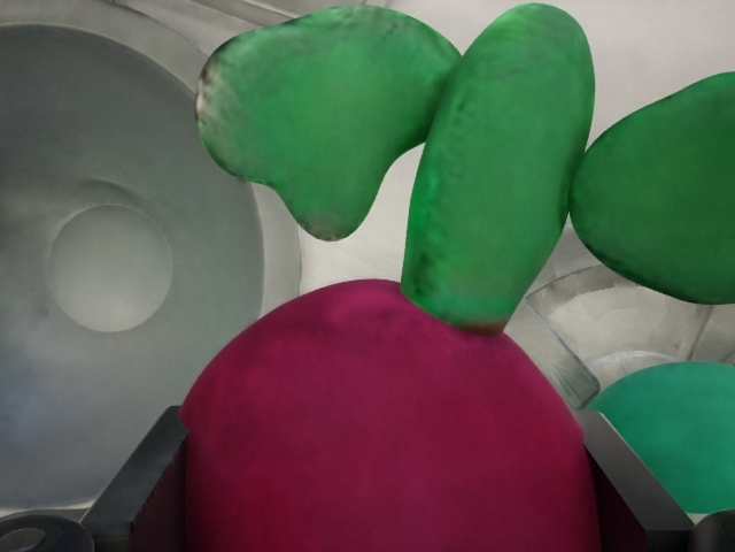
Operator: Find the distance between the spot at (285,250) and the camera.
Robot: 22.1 cm.
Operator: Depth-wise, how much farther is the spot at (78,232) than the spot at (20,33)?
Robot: 5.7 cm.
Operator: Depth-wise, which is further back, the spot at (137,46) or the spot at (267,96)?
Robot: The spot at (137,46).
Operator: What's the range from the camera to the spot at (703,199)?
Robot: 9.2 cm.
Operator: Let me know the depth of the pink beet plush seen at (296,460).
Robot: 8.7 cm.
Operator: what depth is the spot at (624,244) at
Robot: 9.6 cm.
